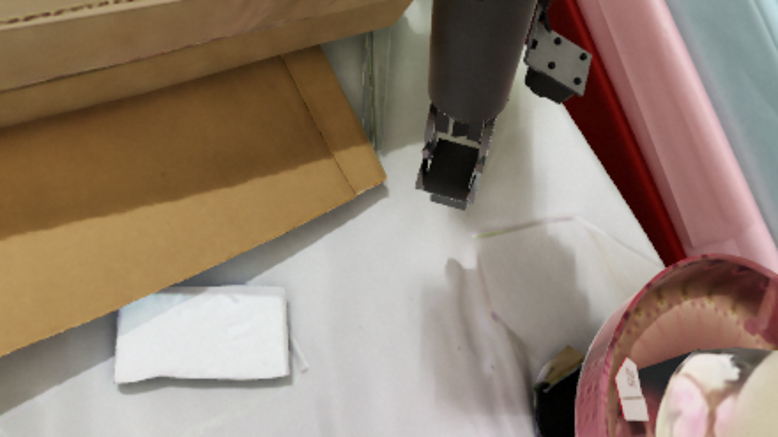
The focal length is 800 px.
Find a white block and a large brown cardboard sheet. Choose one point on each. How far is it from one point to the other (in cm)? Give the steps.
White block: at (161, 319), depth ≈ 45.4 cm
Large brown cardboard sheet: at (243, 147), depth ≈ 49.8 cm
Gap in the image plane ≈ 10.5 cm
Depth gap = 49.8 - 45.4 = 4.4 cm
Total distance = √(gap in the image plane² + depth gap²) = √(10.5² + 4.4²) = 11.4 cm
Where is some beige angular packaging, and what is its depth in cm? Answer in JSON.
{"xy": [738, 416], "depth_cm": 38.3}
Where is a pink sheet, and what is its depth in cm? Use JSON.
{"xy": [674, 108], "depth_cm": 102.6}
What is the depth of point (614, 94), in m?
1.11
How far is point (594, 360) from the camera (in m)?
0.52
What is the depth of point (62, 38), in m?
0.37
